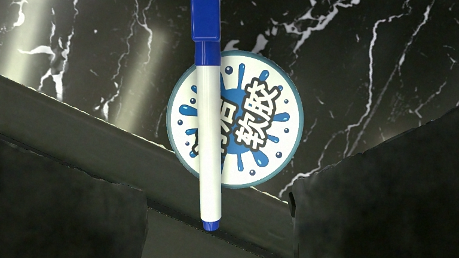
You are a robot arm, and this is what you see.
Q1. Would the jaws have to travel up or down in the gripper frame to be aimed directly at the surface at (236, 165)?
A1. down

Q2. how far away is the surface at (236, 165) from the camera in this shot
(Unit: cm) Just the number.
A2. 14.7

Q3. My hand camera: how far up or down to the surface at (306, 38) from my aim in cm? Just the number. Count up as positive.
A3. 1.1

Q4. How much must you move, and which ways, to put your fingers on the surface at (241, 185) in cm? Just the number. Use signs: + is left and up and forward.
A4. (-0.8, -4.0, 5.5)

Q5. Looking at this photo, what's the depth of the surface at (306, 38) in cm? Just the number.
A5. 20.9

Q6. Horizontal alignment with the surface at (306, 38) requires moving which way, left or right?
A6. right

